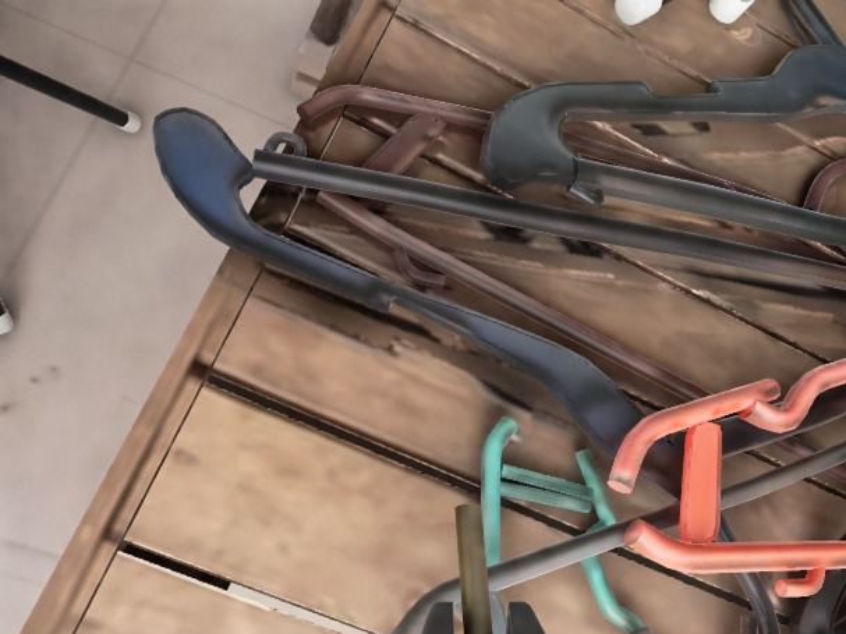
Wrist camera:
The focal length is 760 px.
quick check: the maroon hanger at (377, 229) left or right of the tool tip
left

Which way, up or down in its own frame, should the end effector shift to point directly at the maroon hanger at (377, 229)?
up

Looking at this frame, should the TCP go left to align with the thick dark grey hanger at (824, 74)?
No.

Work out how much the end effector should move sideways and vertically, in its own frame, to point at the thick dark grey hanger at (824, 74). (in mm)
155 right, 35 up

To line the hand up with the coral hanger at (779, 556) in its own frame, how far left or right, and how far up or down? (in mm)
91 right, 63 down

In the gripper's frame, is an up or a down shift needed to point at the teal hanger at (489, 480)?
down

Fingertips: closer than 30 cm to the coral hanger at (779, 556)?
Yes.

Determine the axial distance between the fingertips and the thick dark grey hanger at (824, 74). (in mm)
250

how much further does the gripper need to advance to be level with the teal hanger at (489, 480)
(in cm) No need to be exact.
9

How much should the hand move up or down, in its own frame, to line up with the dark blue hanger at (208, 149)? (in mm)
38 up

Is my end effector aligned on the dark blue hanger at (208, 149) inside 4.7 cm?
No.

